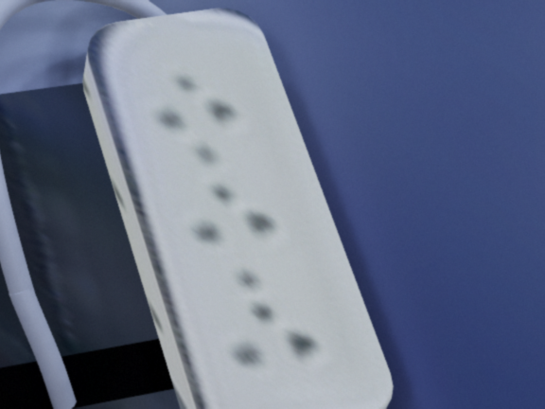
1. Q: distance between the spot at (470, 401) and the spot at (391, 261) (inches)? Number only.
2.0
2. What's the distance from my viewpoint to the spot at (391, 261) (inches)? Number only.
19.8
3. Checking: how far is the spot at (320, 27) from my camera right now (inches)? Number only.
21.5
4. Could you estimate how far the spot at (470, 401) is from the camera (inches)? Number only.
19.0
